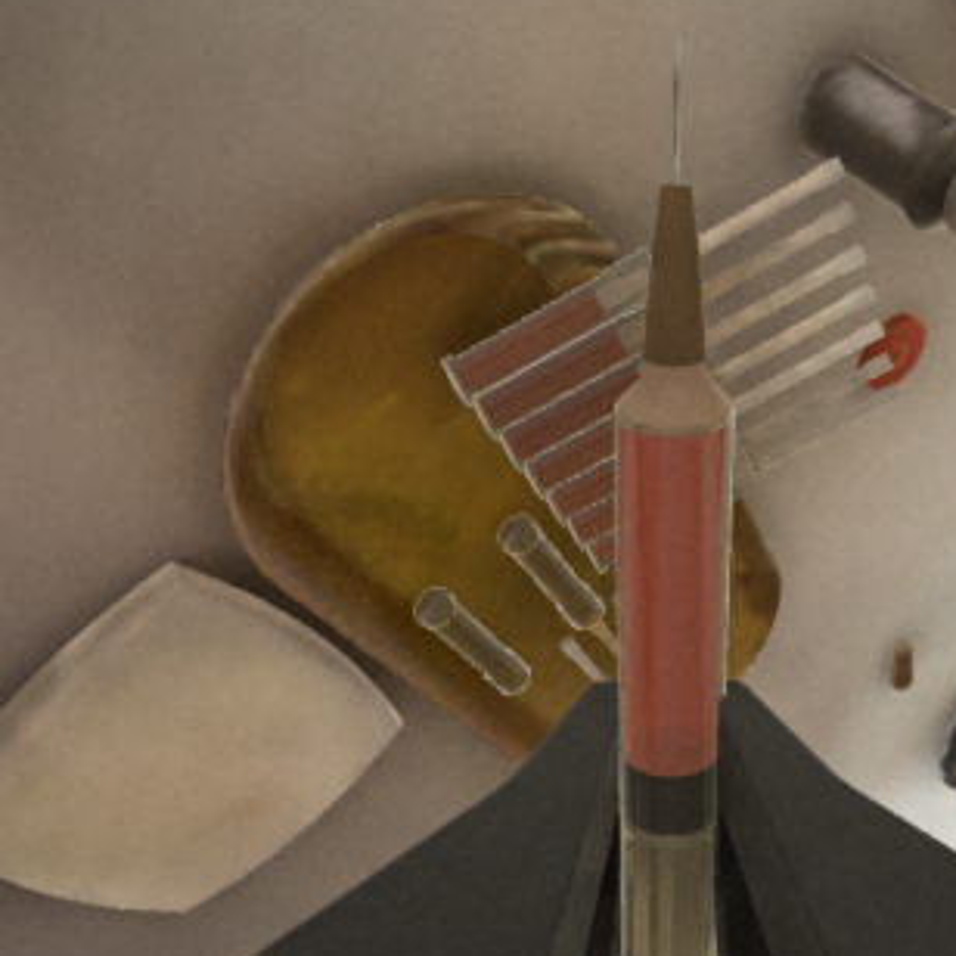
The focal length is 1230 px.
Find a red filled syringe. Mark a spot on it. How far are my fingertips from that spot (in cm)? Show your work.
Where the fingertips would meet: at (666, 729), depth ~ 13.2 cm
Red filled syringe: at (684, 519), depth ~ 10.7 cm
Ahead = object depth - fingertip depth = 10.7 - 13.2 = -2.5 cm
Right of the fingertips ~ 0.1 cm
Down from the fingertips ~ -2.0 cm
Distance = sqrt(ahead**2 + right**2 + down**2) = sqrt((-2.5)**2 + 0.1**2 + (-2.0)**2) = 3.2 cm
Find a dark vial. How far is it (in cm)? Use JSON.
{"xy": [910, 169], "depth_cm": 23.2}
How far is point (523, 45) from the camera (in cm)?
20.3
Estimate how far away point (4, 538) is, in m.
0.205
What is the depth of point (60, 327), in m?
0.187
